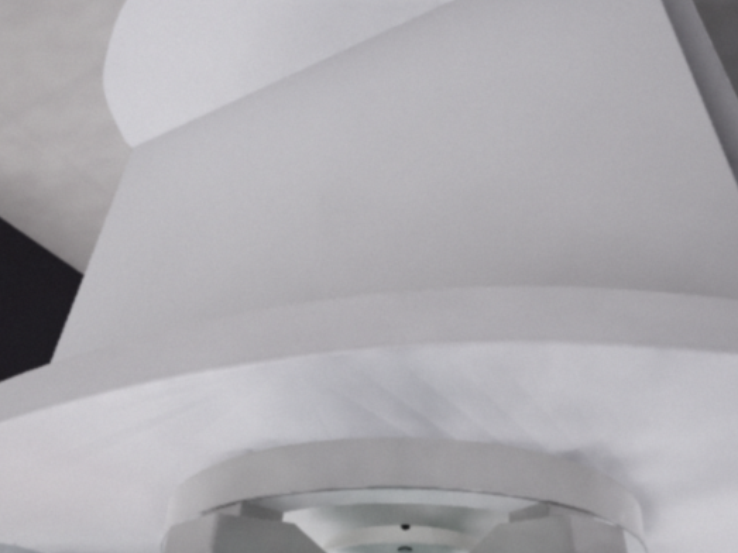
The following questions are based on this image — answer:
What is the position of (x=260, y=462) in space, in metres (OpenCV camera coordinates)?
(-0.023, 0.040, 0.142)

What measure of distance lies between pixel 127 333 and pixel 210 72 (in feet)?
0.47

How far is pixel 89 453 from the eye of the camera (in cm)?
14.9

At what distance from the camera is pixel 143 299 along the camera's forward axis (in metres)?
0.29

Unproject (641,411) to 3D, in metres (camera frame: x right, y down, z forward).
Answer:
(0.052, 0.026, 0.123)

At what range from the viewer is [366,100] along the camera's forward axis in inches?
11.47

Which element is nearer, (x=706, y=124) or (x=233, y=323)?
(x=233, y=323)

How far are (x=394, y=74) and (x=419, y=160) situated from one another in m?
0.06

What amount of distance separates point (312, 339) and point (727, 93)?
181 millimetres

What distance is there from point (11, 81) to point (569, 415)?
0.71 metres

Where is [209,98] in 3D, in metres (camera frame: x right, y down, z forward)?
(-0.084, -0.094, 0.353)

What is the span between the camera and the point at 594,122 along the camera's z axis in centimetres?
21.5

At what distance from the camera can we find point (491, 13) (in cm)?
28.1

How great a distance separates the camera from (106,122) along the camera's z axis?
0.71 metres

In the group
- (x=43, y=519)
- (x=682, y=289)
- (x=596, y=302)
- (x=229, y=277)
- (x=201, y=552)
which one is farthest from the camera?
(x=229, y=277)

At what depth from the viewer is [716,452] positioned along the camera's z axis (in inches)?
5.36

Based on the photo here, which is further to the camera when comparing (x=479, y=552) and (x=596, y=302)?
(x=479, y=552)

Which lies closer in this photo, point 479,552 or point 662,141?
point 479,552

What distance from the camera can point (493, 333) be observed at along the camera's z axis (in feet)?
0.35

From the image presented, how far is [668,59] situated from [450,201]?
0.09 metres

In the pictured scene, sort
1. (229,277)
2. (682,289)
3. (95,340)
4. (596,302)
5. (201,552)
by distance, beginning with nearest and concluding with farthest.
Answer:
(596,302) → (201,552) → (682,289) → (229,277) → (95,340)

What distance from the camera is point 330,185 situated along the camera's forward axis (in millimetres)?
269

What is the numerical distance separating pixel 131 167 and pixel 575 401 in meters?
0.31
